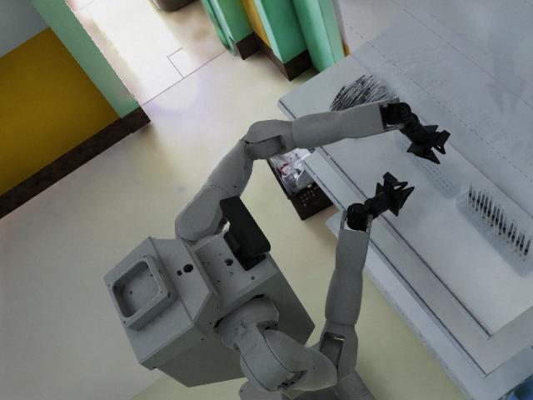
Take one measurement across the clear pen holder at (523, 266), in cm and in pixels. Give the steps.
Real size ≈ 30.7 cm
Edges: (459, 195), (530, 270)
Apparent size = √((530 - 459)² + (270 - 195)²) = 103 px
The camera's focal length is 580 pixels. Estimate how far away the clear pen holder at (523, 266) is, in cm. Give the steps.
Distance = focal length · real size / apparent size = 580 · 30.7 / 103 = 172.9 cm
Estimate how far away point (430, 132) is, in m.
1.733
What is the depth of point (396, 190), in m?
1.859
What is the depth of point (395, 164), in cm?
203.6
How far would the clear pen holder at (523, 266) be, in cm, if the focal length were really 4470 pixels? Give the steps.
Distance = focal length · real size / apparent size = 4470 · 30.7 / 103 = 1332.3 cm
